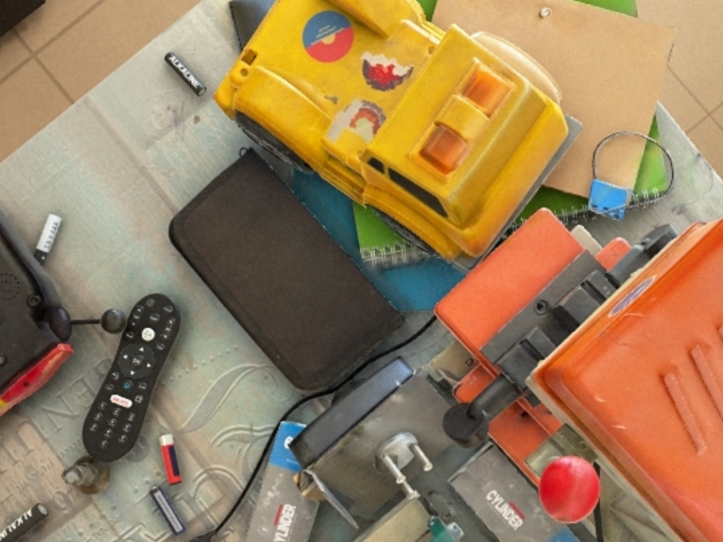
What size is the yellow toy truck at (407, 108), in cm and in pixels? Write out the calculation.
Physical span ≈ 24.6 cm
Edges: (264, 17), (536, 191)
Span in pixels = √((536 − 264)² + (191 − 17)²) = 323 px
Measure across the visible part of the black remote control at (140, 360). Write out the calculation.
Physical span ≈ 14.6 cm
Edges: (98, 461), (168, 295)
Span in pixels = √((168 − 98)² + (461 − 295)²) = 180 px
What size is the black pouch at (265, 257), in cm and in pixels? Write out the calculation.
Physical span ≈ 19.1 cm
Edges: (203, 187), (358, 362)
Span in pixels = √((358 − 203)² + (362 − 187)²) = 234 px
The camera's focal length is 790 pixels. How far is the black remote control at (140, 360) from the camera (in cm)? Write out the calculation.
Distance from the camera = focal length × physical span / span in pixels = 790 × 14.6 / 180 = 64.1 cm
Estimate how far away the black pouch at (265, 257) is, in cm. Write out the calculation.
Distance from the camera = focal length × physical span / span in pixels = 790 × 19.1 / 234 = 64.5 cm
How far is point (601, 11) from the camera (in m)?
0.65
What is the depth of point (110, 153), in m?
0.68
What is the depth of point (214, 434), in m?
0.67
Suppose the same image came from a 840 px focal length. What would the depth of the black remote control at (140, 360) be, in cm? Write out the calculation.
Distance from the camera = focal length × physical span / span in pixels = 840 × 14.6 / 180 = 68.1 cm
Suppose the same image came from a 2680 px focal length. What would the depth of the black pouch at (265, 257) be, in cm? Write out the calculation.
Distance from the camera = focal length × physical span / span in pixels = 2680 × 19.1 / 234 = 218.8 cm
